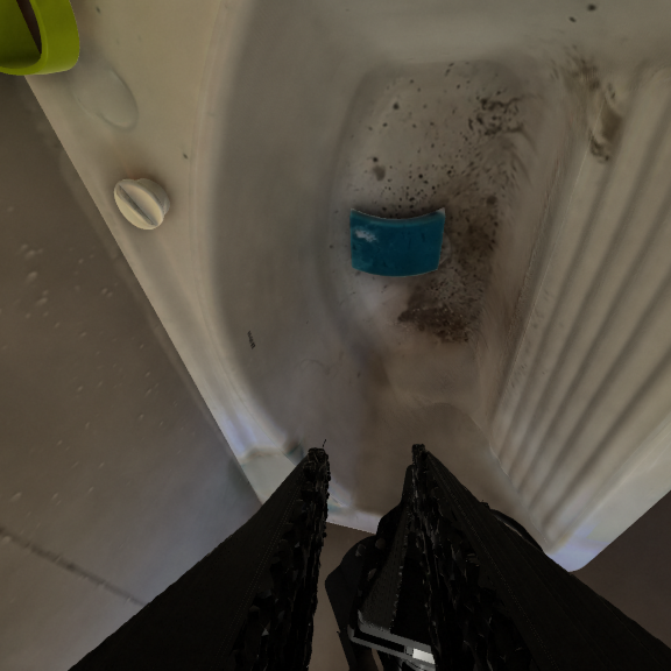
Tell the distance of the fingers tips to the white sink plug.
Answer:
18.1 cm.
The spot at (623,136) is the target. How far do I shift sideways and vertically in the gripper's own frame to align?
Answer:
13.8 cm right, then 10.0 cm up.
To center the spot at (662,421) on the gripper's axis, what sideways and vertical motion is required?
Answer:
18.0 cm right, then 5.5 cm down.
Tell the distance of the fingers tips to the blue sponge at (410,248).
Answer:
35.1 cm.
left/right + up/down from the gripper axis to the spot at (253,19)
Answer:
4.8 cm left, then 14.1 cm up.
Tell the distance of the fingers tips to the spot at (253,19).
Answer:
18.7 cm.
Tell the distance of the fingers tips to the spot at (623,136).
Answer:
21.4 cm.
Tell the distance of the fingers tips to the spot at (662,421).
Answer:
20.8 cm.
